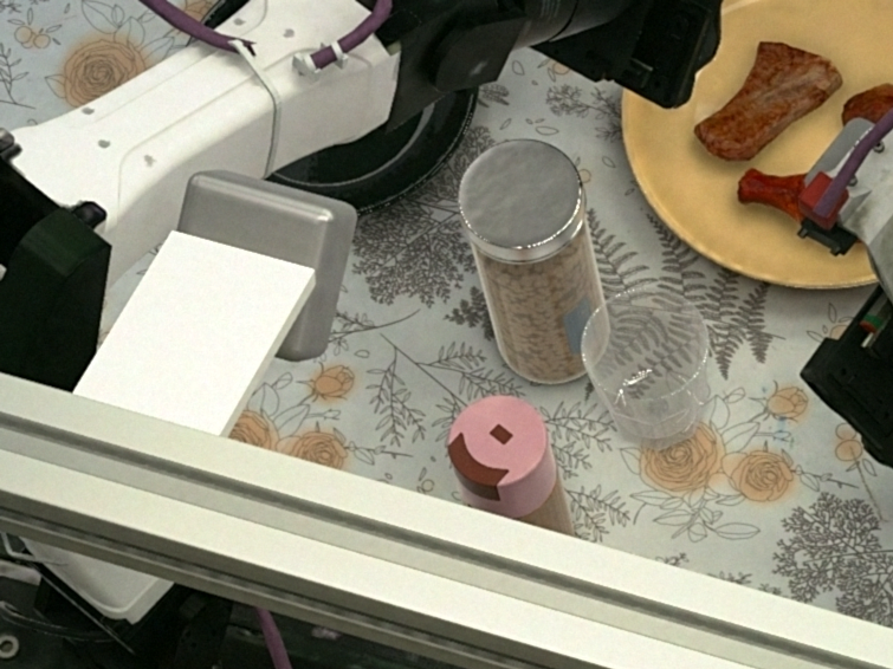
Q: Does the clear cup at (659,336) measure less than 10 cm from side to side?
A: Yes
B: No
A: A
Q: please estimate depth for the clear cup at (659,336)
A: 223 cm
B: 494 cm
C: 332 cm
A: A
